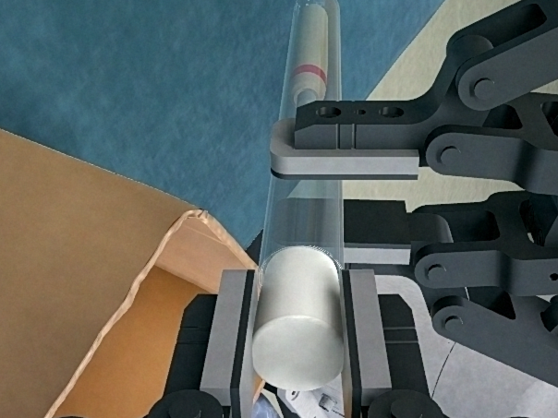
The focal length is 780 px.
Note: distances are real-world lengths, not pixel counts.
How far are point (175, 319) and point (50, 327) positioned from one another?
0.14m

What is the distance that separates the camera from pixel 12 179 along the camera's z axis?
1.101ft

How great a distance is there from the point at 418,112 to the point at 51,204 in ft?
0.59

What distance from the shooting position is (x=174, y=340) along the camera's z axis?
417 mm

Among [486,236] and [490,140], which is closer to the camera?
[490,140]

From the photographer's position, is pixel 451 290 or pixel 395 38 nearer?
pixel 451 290

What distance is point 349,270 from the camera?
15.9 cm

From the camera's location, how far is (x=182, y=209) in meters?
0.30

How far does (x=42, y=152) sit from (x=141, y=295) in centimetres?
12.4

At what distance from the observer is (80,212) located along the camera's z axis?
312mm

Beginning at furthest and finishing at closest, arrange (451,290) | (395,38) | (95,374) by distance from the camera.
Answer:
(395,38), (95,374), (451,290)

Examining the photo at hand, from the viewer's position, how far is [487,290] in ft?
0.77

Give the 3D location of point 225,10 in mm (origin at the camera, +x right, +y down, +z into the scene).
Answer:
(-36, -135, 528)

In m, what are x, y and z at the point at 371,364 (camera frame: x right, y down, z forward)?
(0.016, 0.027, 0.134)

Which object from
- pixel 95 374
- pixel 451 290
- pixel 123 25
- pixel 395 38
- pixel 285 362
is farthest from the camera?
pixel 395 38

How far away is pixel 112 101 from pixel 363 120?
303 mm

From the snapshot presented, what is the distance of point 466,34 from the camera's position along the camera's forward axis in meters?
0.19

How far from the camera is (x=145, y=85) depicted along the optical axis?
0.49 metres

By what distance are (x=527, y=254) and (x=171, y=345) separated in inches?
10.04

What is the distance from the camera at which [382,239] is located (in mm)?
208

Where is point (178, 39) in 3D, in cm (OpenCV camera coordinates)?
(-6.4, -10.9, 49.9)

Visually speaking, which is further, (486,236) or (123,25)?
(123,25)

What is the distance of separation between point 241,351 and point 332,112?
0.08m
